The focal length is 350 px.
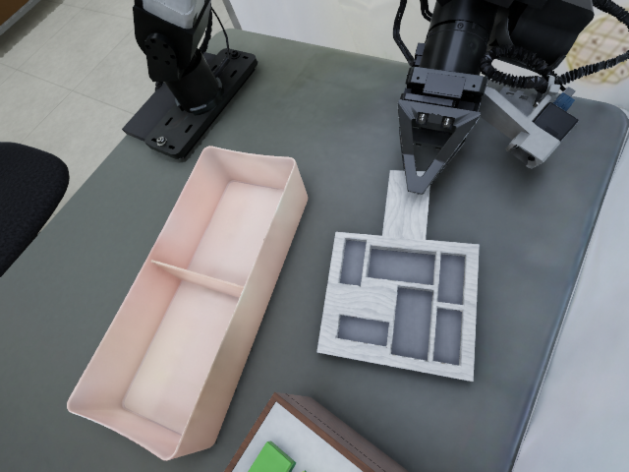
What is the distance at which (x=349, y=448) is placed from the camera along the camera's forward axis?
21.2cm

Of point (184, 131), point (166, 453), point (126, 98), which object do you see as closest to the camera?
point (166, 453)

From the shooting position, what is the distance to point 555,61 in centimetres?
33.2

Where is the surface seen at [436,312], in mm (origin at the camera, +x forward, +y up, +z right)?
(315, -68, 109)

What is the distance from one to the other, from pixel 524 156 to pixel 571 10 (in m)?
0.124

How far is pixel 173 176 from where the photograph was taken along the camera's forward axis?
1.574 ft

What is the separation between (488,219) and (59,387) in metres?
0.487

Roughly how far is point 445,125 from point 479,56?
0.077 metres

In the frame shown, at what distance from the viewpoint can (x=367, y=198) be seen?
0.400m

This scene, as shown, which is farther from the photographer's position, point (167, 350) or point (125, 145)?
point (125, 145)

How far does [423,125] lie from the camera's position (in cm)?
31.5

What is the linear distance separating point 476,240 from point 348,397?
0.196 metres

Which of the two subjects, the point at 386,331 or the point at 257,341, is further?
the point at 257,341

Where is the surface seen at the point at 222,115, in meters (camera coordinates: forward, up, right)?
(0.512, 0.175, -0.133)

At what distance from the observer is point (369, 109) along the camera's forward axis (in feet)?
1.499

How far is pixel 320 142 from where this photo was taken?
0.451 meters

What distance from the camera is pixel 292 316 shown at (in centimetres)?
35.9
